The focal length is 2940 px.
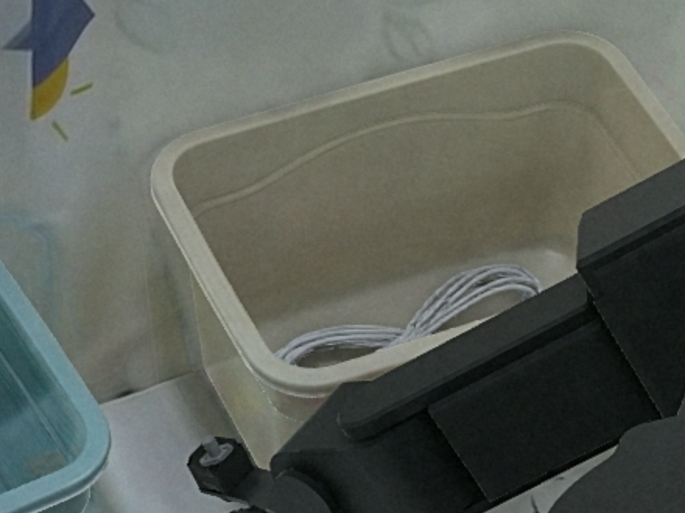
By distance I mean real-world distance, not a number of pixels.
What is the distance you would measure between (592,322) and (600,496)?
12.57 inches

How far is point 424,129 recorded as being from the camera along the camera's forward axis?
6.060ft

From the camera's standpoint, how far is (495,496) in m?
1.49

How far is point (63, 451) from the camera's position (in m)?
1.67

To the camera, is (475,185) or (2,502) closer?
(2,502)

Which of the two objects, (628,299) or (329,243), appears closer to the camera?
(628,299)

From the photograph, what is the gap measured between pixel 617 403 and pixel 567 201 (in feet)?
1.54

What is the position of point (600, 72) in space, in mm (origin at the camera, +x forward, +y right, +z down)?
(1852, 162, -116)

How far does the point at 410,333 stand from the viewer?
1867 millimetres

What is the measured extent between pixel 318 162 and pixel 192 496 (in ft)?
0.72

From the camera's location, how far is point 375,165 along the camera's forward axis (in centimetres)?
184.9

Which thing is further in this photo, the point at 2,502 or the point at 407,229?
the point at 407,229

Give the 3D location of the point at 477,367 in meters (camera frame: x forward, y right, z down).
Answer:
(1.468, 0.067, 0.056)

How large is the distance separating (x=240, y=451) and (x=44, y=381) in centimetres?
11.9

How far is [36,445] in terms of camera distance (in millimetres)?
1713

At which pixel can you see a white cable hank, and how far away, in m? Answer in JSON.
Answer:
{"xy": [389, 339], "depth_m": 1.877}

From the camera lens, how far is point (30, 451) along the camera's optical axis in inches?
68.04

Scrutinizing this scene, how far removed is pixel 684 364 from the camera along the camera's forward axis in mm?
1437
